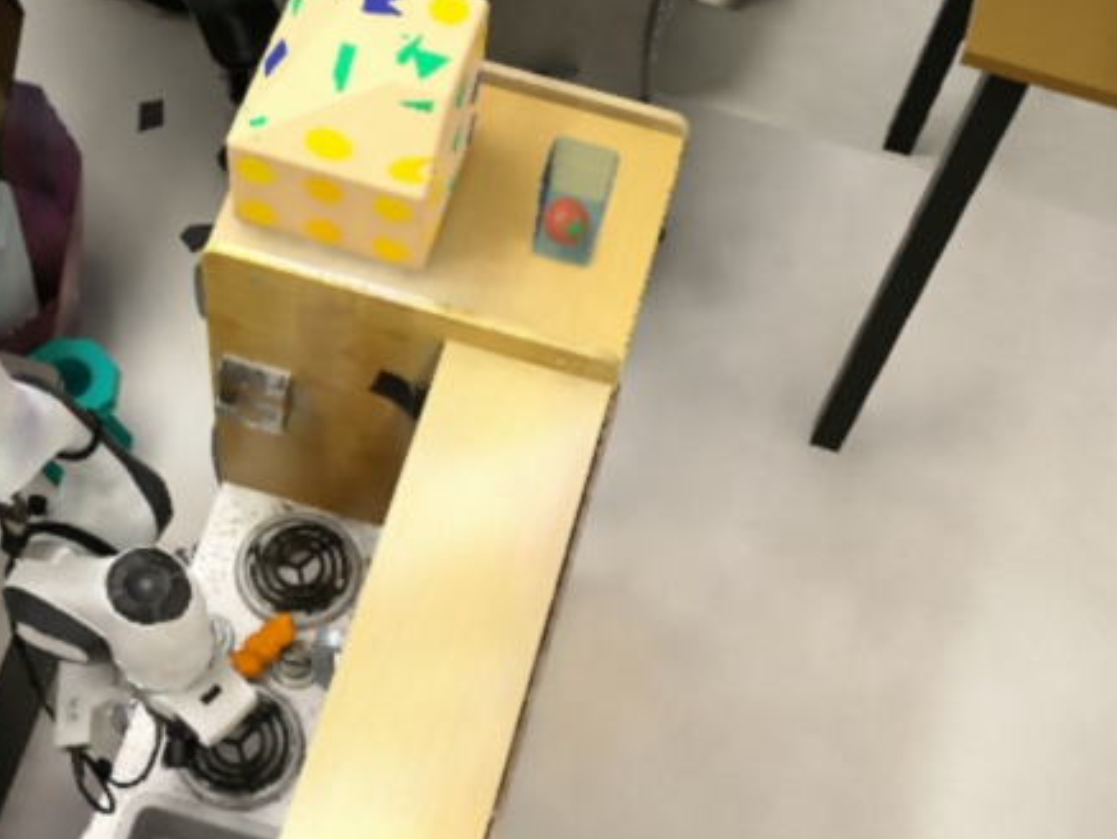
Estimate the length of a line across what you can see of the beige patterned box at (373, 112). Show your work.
Real span ≈ 20.1 cm
Edges: (255, 78), (468, 139)
Span in the image = √((468 − 255)² + (139 − 78)²) = 222 px
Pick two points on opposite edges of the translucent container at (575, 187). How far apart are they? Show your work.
Real span ≈ 11.6 cm
Edges: (554, 262), (588, 142)
Span in the image = √((588 − 554)² + (262 − 142)²) = 125 px
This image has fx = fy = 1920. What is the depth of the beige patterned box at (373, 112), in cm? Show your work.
Distance = focal length × real span / span in the image = 1920 × 20.1 / 222 = 173.8 cm
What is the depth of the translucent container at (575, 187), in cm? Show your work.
Distance = focal length × real span / span in the image = 1920 × 11.6 / 125 = 178.2 cm
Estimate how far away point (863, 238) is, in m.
3.006
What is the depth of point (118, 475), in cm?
165.2
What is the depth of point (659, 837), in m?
2.538
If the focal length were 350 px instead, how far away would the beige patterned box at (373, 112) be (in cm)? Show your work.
Distance = focal length × real span / span in the image = 350 × 20.1 / 222 = 31.7 cm
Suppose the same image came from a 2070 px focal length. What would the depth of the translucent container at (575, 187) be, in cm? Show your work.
Distance = focal length × real span / span in the image = 2070 × 11.6 / 125 = 192.1 cm
